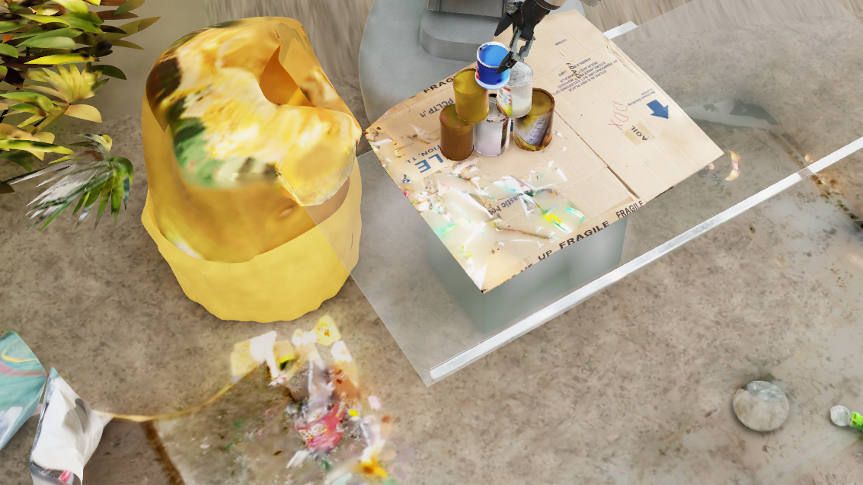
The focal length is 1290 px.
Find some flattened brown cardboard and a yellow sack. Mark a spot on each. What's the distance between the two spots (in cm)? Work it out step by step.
Flattened brown cardboard: pixel (612, 152), depth: about 273.6 cm
Yellow sack: pixel (257, 117), depth: about 260.1 cm
Offset across the image: about 73.0 cm
Depth offset = 273.6 - 260.1 = 13.5 cm
Straight-line distance = sqrt(offset across the image^2 + depth offset^2) = sqrt(73.0^2 + 13.5^2) = 74.2 cm
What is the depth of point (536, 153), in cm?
273.4
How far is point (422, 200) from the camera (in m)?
2.653
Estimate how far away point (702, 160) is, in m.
2.726
